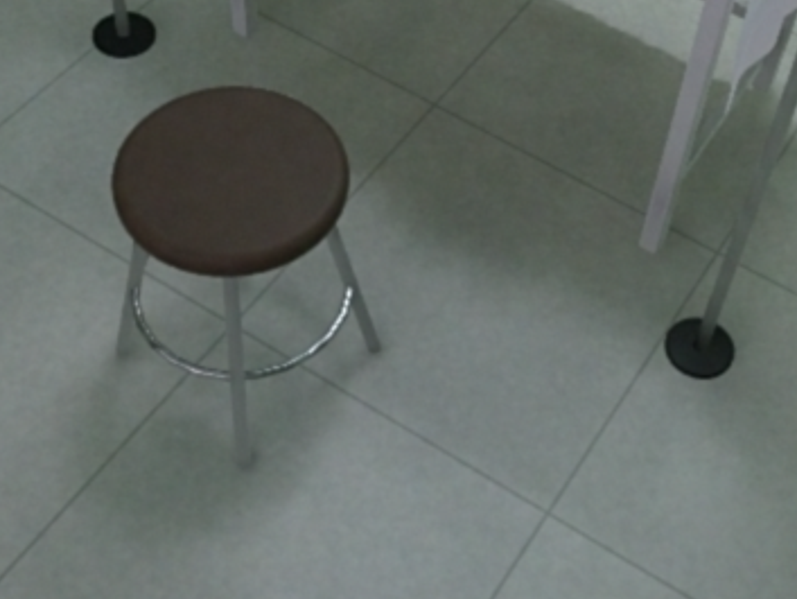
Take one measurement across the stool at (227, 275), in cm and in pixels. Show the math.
Actual span ≈ 34.0 cm
Edges: (124, 294), (347, 255)
Apparent span = √((347 − 124)² + (294 − 255)²) = 226 px
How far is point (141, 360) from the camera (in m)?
2.21
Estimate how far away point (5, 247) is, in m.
2.32
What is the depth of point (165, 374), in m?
2.20
